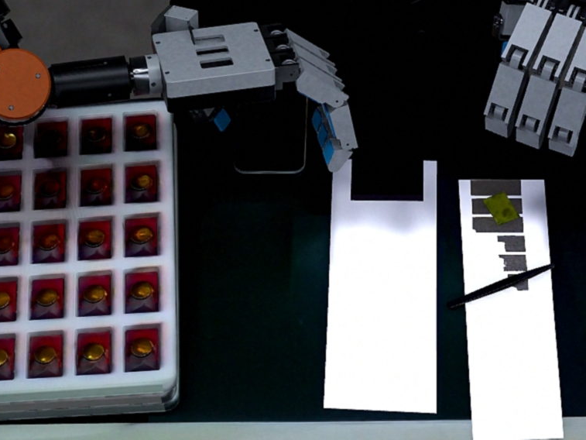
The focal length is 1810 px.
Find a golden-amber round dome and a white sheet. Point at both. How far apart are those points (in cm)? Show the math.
Golden-amber round dome: at (97, 354), depth ~ 183.5 cm
White sheet: at (401, 290), depth ~ 189.5 cm
Gap across the image ~ 32.0 cm
Depth gap = 189.5 - 183.5 = 6.0 cm
Total distance = sqrt(gap across the image**2 + depth gap**2) = sqrt(32.0**2 + 6.0**2) = 32.6 cm
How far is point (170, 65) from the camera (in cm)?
186.1
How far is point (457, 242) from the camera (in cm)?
192.5
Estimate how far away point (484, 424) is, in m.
1.799
